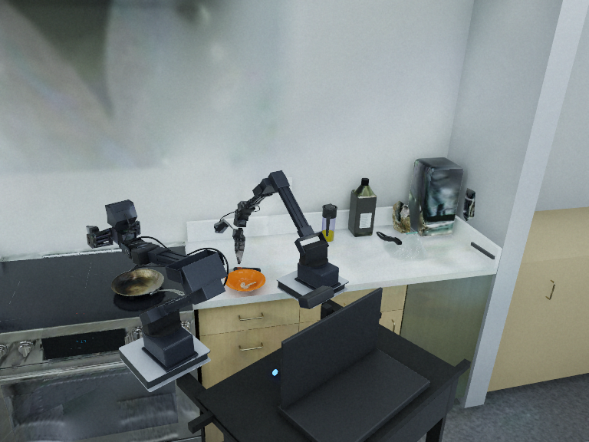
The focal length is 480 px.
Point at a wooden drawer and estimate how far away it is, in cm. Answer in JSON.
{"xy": [271, 312], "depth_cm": 204.8}
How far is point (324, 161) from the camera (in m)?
2.42
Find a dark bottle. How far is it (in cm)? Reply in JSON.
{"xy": [365, 196], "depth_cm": 240.4}
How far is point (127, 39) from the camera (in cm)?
196.7
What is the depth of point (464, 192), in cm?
246.5
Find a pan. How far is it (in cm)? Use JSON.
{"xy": [127, 287], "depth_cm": 198.3}
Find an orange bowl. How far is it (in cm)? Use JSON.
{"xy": [234, 282], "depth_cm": 203.3}
